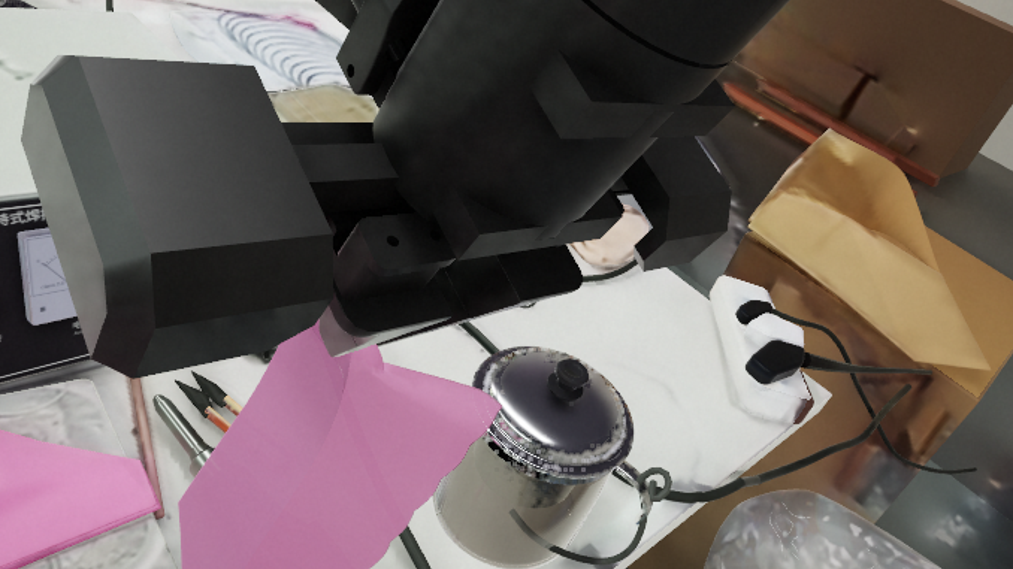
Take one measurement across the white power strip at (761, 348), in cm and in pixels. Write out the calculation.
Physical span ~ 8.0 cm
Edges: (727, 359), (803, 336)
Span in pixels = sqrt((803 - 727)**2 + (359 - 336)**2) = 79 px
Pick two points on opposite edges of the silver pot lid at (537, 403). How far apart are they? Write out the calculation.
Physical span ~ 10.6 cm
Edges: (475, 373), (630, 450)
Span in pixels = sqrt((630 - 475)**2 + (450 - 373)**2) = 173 px
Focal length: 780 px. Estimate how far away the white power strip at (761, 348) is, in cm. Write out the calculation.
Distance = focal length * physical span / span in pixels = 780 * 8.0 / 79 = 79.0 cm
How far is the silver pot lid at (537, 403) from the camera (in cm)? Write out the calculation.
Distance = focal length * physical span / span in pixels = 780 * 10.6 / 173 = 47.8 cm
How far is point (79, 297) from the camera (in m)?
0.140
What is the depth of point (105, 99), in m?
0.139
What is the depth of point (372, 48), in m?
0.177
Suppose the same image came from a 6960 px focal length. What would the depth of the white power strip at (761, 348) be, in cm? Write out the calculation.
Distance = focal length * physical span / span in pixels = 6960 * 8.0 / 79 = 704.8 cm
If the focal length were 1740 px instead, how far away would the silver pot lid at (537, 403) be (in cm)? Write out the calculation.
Distance = focal length * physical span / span in pixels = 1740 * 10.6 / 173 = 106.6 cm
